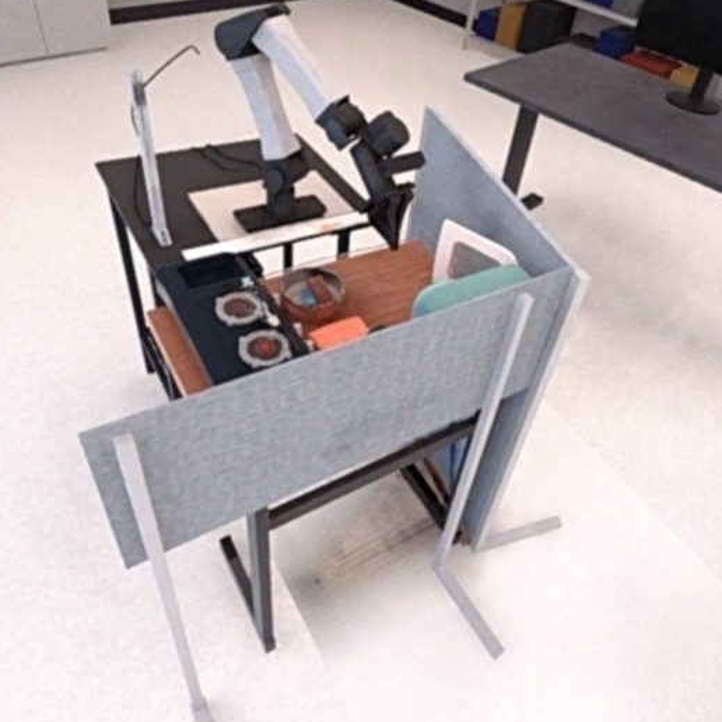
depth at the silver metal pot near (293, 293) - 47.0 inches.
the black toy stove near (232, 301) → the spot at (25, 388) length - 44.6 inches.
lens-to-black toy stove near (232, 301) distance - 43.4 inches.
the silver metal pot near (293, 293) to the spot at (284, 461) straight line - 15.0 inches.
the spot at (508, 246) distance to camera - 46.7 inches.
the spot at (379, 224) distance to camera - 46.5 inches.
